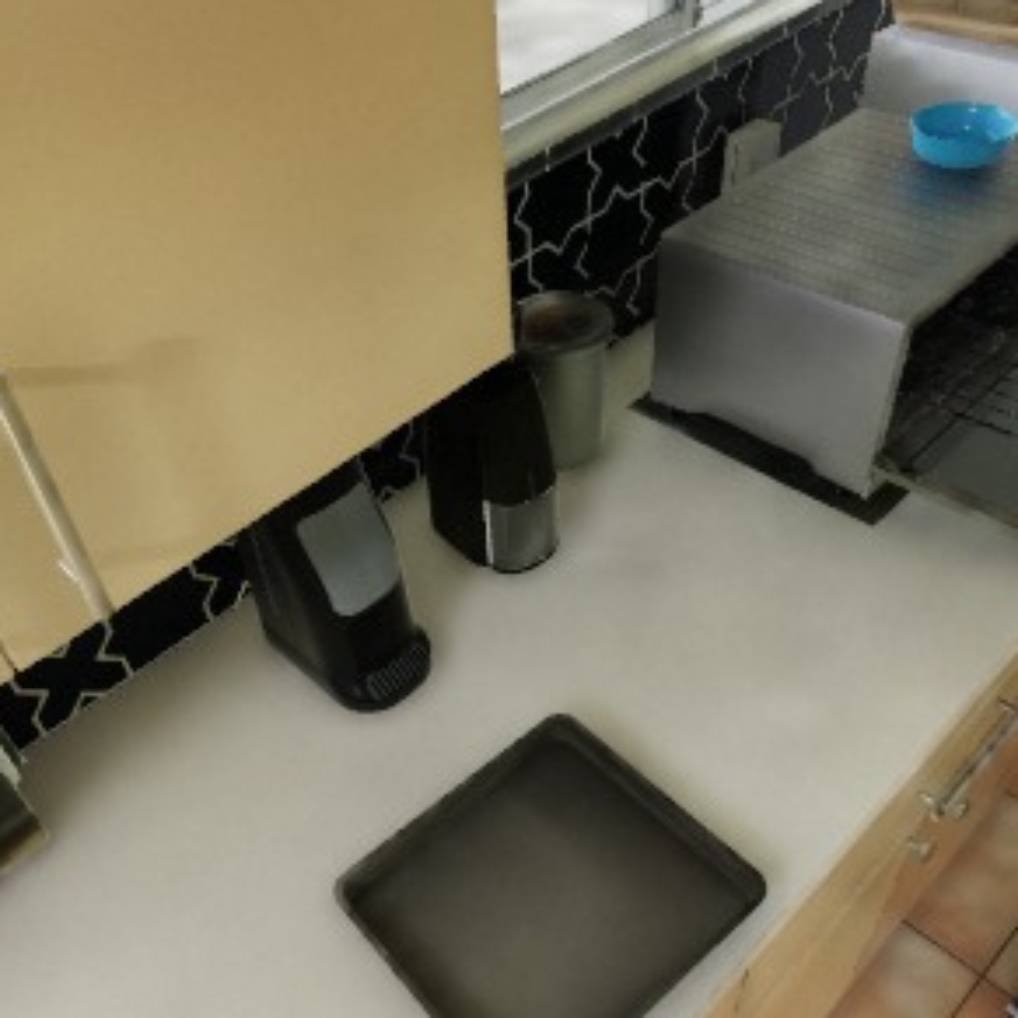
Q: Guess how far the silver toaster oven is from the lens. Measure in cm.
A: 105.4 cm
Q: Tell me how wide the black tray at <515, 900> is. Measure in cm.
A: 28.5 cm
